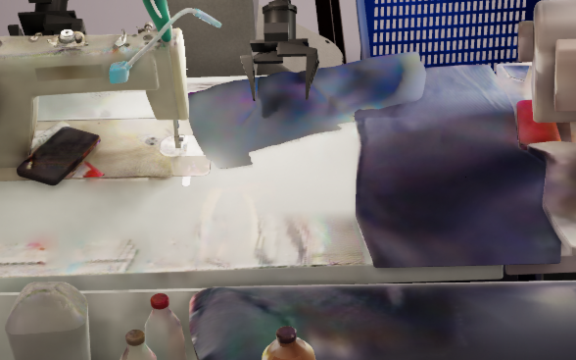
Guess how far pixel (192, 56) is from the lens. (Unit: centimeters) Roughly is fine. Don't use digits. Four hundred sixty centimetres.
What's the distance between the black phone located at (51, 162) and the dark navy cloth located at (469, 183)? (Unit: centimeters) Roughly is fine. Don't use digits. Seventy-three centimetres.
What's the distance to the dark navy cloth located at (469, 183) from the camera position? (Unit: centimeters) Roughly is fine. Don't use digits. Four hundred centimetres.
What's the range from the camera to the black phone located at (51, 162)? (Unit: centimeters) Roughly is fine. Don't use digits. Four hundred eleven centimetres.
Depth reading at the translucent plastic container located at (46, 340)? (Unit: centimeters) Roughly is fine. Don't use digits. Three hundred seventy-eight centimetres.
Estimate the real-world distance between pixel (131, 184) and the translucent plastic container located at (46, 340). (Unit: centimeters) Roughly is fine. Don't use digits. Thirty-nine centimetres.
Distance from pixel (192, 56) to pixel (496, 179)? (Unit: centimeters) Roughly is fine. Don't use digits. Eighty-four centimetres.
